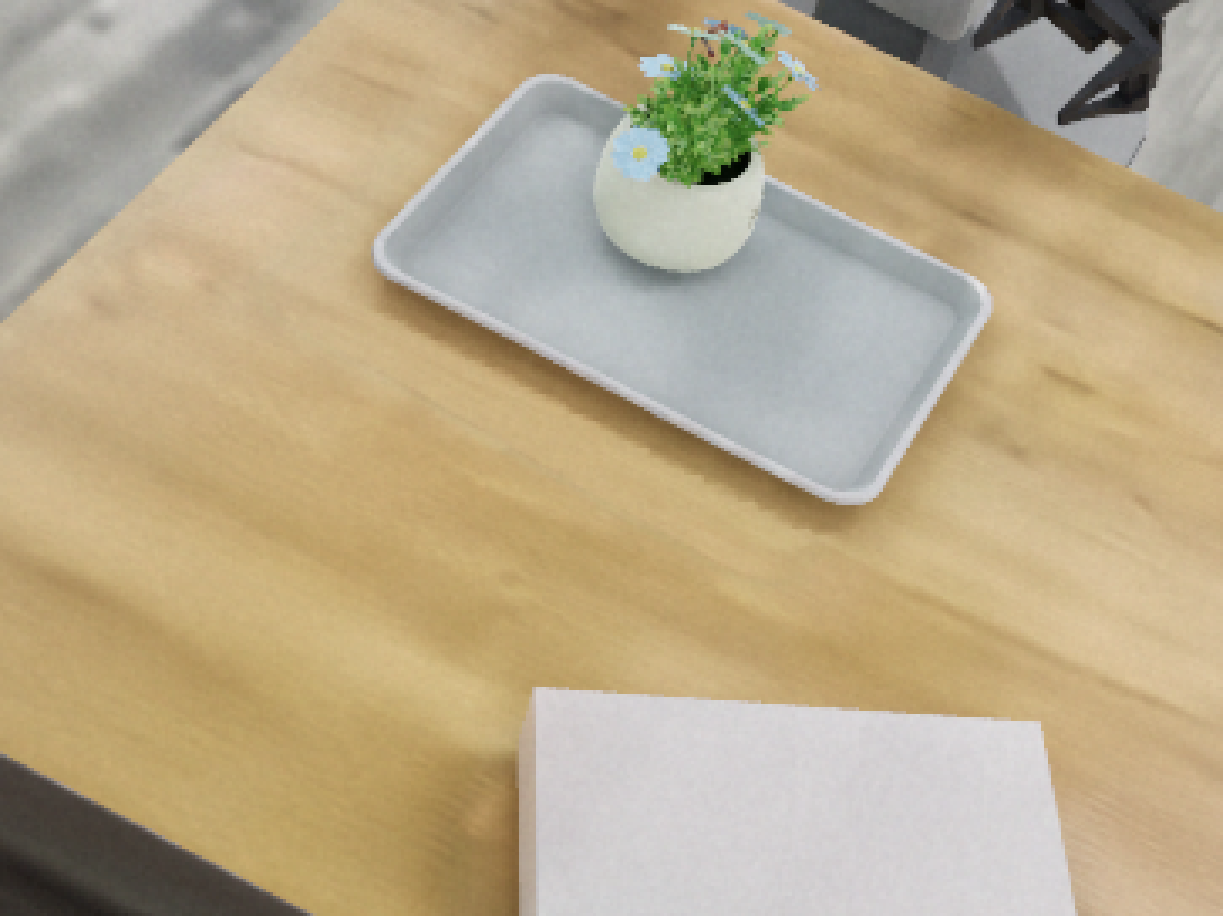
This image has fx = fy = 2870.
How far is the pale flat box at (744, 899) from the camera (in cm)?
169.1
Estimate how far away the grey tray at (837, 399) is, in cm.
205.4
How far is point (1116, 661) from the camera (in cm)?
192.7
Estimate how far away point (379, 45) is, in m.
2.15
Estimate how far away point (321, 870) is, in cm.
163.7
